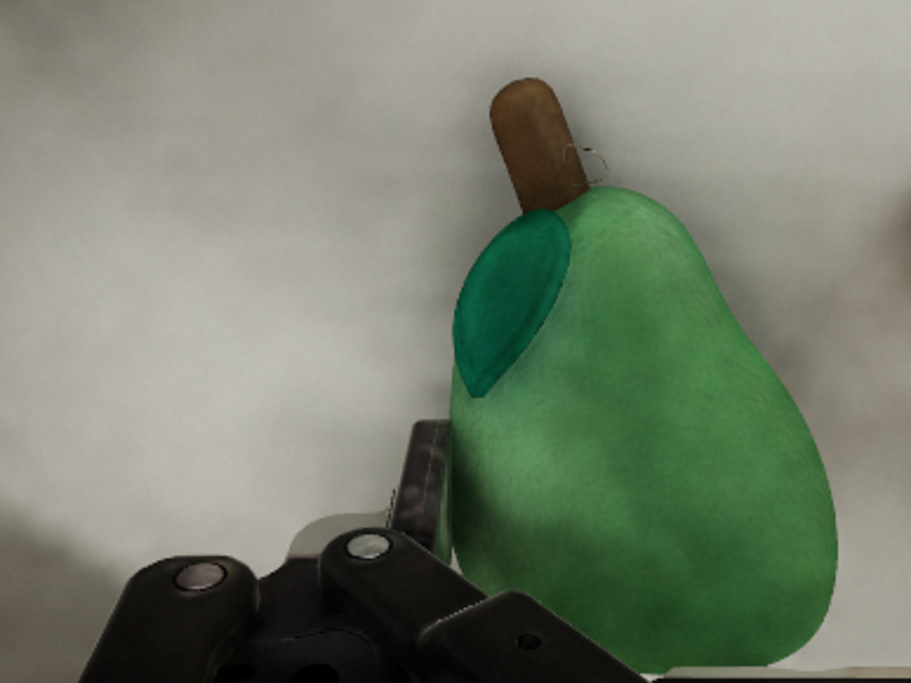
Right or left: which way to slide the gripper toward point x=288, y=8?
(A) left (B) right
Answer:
(A)
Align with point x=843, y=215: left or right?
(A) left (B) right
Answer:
(B)
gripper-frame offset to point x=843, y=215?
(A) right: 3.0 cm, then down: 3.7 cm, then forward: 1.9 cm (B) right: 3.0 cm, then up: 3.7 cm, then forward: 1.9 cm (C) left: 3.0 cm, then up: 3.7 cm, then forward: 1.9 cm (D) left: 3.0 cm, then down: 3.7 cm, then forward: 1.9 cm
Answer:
(B)
